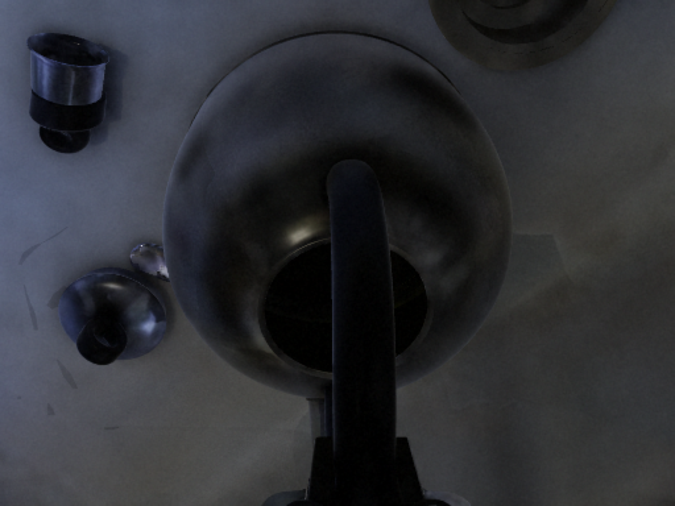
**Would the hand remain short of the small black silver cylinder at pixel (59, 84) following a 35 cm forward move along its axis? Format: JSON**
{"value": false}

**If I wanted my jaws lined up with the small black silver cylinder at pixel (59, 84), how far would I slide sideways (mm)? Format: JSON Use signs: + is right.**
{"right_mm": -153}

